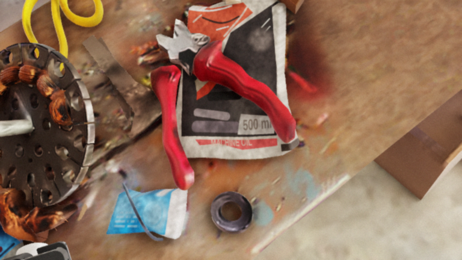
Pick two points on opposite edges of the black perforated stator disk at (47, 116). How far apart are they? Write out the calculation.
Physical size ≈ 13.6 cm
Opposite edges: (47, 45), (47, 205)
Size in pixels = 205 - 45 = 160 px
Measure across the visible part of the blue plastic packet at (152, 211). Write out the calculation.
Physical size ≈ 6.1 cm
Opposite edges: (115, 207), (184, 216)
Size in pixels = √((184 - 115)² + (216 - 207)²) = 70 px
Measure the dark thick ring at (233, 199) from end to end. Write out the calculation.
Physical size ≈ 3.7 cm
Opposite edges: (231, 191), (231, 234)
Size in pixels = 234 - 191 = 43 px
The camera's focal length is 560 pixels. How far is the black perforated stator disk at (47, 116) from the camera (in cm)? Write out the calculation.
Depth = focal length × physical size / size in pixels = 560 × 13.6 / 160 = 47.6 cm
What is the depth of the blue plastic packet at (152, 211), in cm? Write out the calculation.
Depth = focal length × physical size / size in pixels = 560 × 6.1 / 70 = 48.8 cm
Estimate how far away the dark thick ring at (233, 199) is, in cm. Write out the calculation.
Depth = focal length × physical size / size in pixels = 560 × 3.7 / 43 = 48.2 cm
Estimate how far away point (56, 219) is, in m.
0.48
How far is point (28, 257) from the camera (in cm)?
37.1
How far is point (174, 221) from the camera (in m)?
0.48
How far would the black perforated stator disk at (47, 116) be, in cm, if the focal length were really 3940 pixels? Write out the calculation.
Depth = focal length × physical size / size in pixels = 3940 × 13.6 / 160 = 334.9 cm
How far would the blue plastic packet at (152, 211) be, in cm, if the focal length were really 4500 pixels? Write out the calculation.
Depth = focal length × physical size / size in pixels = 4500 × 6.1 / 70 = 392.1 cm
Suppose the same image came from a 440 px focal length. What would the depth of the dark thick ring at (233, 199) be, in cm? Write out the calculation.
Depth = focal length × physical size / size in pixels = 440 × 3.7 / 43 = 37.9 cm
